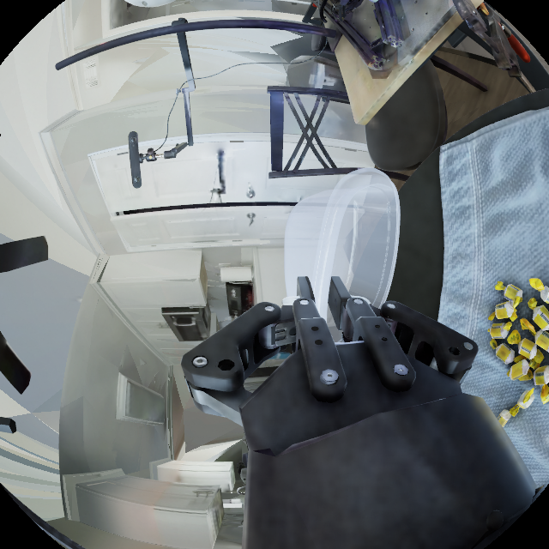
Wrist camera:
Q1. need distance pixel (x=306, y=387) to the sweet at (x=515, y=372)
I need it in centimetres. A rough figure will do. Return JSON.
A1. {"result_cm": 23}

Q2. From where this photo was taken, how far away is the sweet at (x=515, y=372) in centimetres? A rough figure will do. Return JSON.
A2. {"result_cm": 13}

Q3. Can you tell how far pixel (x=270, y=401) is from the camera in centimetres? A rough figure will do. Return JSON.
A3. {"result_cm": 7}

